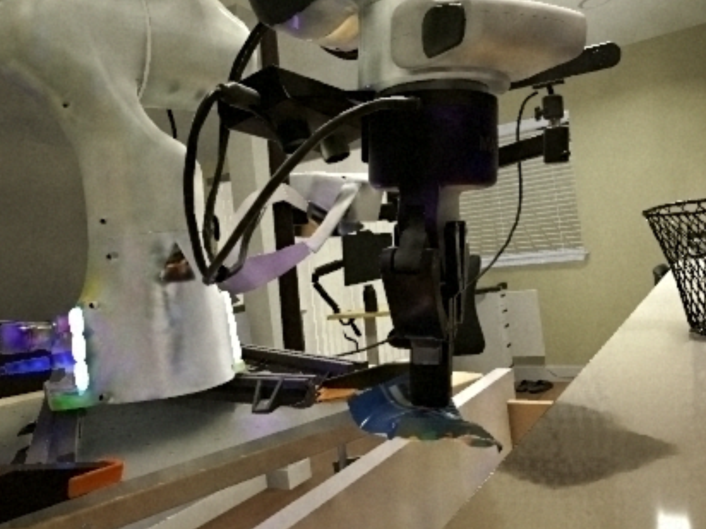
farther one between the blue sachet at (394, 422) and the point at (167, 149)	point at (167, 149)
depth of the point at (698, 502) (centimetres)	18.6
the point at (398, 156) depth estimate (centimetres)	29.4
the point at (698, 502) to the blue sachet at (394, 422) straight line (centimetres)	15.2
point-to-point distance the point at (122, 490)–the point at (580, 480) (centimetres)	29.6
